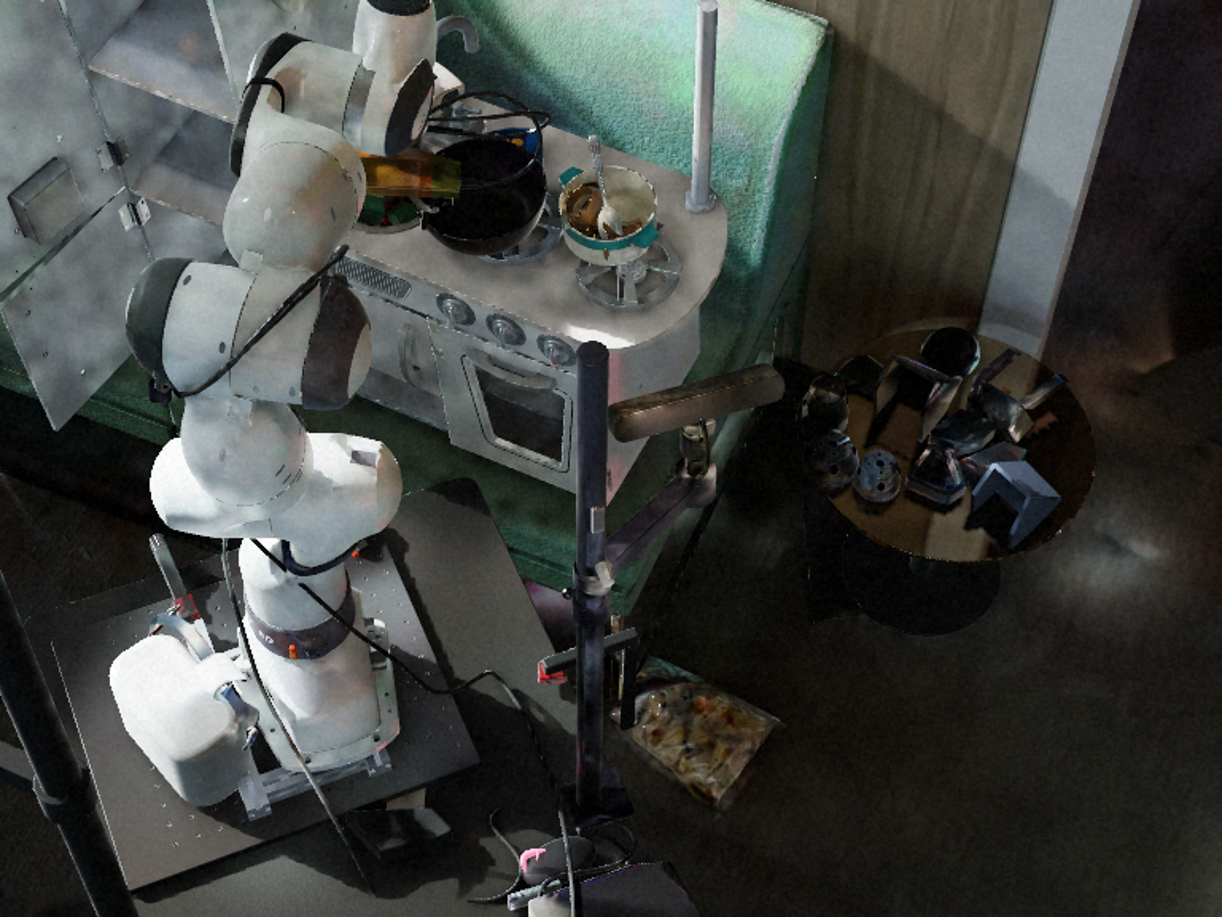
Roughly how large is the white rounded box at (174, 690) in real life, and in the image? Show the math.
Physical span ~ 19.2 cm
Edges: (136, 644), (246, 776)
Span in pixels = sqrt((246 - 136)**2 + (776 - 644)**2) = 172 px
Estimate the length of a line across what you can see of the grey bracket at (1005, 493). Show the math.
Physical span ~ 10.7 cm
Edges: (985, 473), (1037, 525)
Span in pixels = sqrt((1037 - 985)**2 + (525 - 473)**2) = 74 px
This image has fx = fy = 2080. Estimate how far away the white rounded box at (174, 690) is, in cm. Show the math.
Distance = focal length * physical span / span in pixels = 2080 * 19.2 / 172 = 232.2 cm
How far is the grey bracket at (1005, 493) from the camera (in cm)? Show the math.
Distance = focal length * physical span / span in pixels = 2080 * 10.7 / 74 = 300.8 cm
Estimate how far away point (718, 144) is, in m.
3.034
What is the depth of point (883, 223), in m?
3.319
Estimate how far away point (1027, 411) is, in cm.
316.6
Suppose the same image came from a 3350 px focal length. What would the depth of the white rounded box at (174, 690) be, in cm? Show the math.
Distance = focal length * physical span / span in pixels = 3350 * 19.2 / 172 = 374.0 cm
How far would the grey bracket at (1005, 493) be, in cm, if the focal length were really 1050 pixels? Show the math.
Distance = focal length * physical span / span in pixels = 1050 * 10.7 / 74 = 151.8 cm
